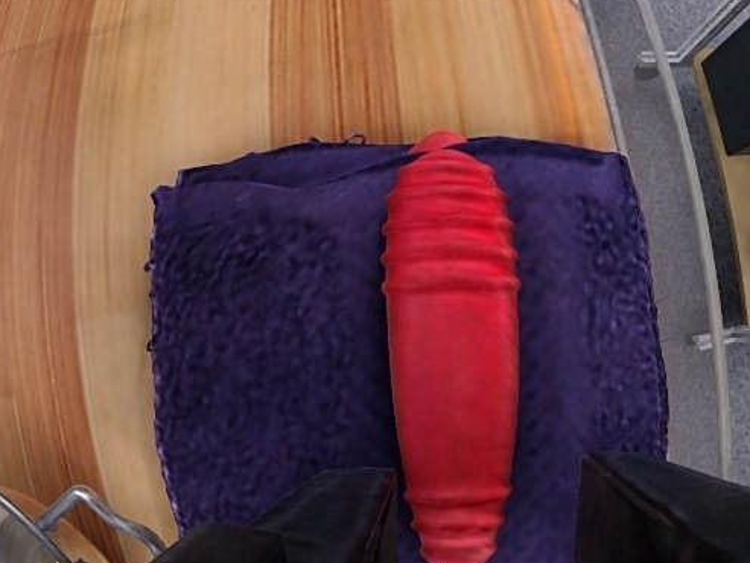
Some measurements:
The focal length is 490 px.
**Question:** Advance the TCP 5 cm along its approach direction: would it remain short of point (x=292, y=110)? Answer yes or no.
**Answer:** no

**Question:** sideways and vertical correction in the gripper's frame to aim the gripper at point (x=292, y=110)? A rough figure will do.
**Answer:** 4 cm left / 8 cm up

